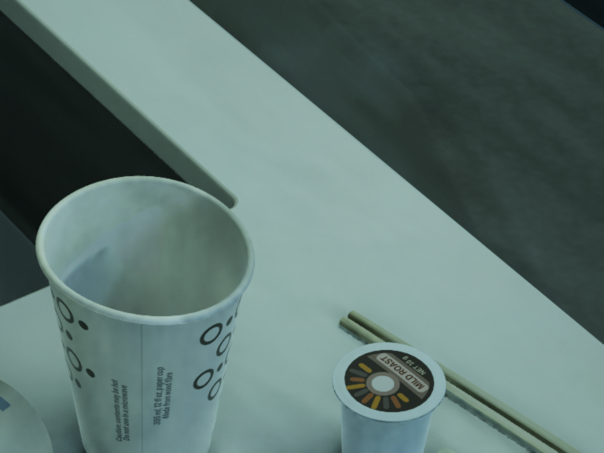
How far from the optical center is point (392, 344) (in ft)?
3.237

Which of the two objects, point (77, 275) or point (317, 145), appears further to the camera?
point (317, 145)

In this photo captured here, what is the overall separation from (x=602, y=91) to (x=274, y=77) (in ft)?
5.055

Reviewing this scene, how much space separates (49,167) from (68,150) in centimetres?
3.5

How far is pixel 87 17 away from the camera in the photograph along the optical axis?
1.258 metres

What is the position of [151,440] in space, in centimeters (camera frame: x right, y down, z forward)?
(-6.6, 9.4, 95.3)

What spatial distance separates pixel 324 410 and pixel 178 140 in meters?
0.218

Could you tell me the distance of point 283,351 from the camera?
1.047 metres

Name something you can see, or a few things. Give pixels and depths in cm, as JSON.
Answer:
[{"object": "paper cup", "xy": [120, 248], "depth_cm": 97.7}, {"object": "white coffee pod", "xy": [373, 420], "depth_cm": 94.9}, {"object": "wooden chopstick", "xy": [513, 429], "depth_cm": 100.8}]

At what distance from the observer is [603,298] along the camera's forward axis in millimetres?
2405

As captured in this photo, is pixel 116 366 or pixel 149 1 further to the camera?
pixel 149 1

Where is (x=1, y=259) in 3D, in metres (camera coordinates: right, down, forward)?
(-0.185, 0.021, 1.345)

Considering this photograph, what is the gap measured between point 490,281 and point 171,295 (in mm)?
186

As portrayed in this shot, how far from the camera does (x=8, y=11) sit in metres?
1.283

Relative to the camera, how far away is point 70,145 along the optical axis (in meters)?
1.281

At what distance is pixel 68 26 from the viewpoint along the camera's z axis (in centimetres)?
125.1

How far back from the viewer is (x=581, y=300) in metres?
2.401

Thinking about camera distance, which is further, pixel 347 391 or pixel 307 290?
pixel 307 290
